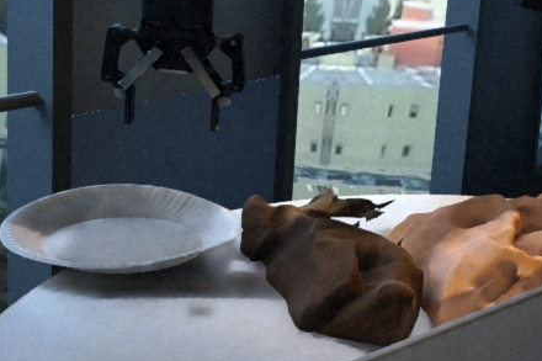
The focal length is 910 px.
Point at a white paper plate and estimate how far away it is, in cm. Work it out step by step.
Pixel: (96, 237)
Endpoints: (0, 228), (241, 228)
Size in the image = 241 − 0 = 241 px
True size ≈ 22.2 cm
Depth = focal length × true size / size in the image = 910 × 22.2 / 241 = 83.8 cm
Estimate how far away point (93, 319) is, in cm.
70.8
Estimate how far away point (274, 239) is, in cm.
83.2
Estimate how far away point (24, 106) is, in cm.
209.8
